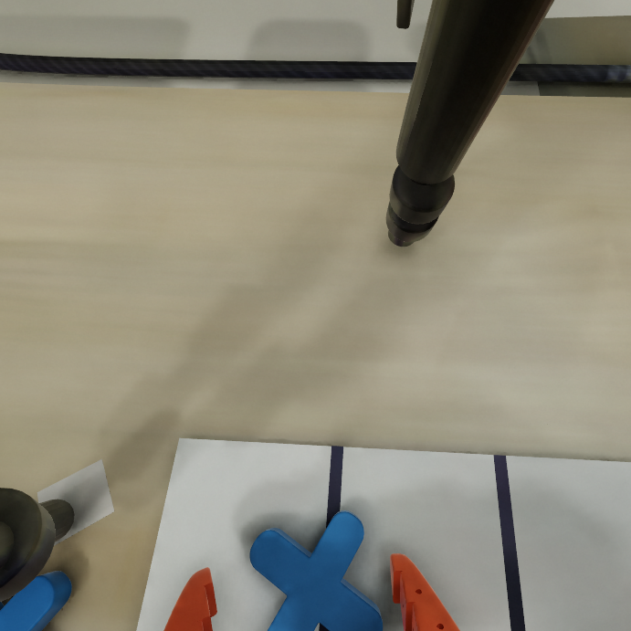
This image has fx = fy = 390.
the depth at pixel x=490, y=538? Reply in plain English.
Answer:
In this image, the depth of pixel x=490, y=538 is roughly 13.4 cm.
the depth at pixel x=173, y=14? Reply in plain English.
Answer:
In this image, the depth of pixel x=173, y=14 is roughly 32.1 cm.
the depth at pixel x=27, y=277? Reply in plain English.
Answer:
In this image, the depth of pixel x=27, y=277 is roughly 18.2 cm.
wrist view, fingers at pixel x=173, y=14, up or down? Reply in plain English.
Answer:
Aiming the end effector at pixel x=173, y=14 requires, in the camera image, a move up.
Is pixel x=490, y=538 located on the left relative to the gripper in this image? Reply YES or NO.
Answer:
NO.
In this wrist-cam shot, is pixel x=173, y=14 on the left or the right side of the fingers? Reply in plain English.
Answer:
Pixel x=173, y=14 is positioned to the gripper's left.
Looking down from my wrist, is pixel x=27, y=277 off to my left? Reply YES or NO.
Answer:
YES.
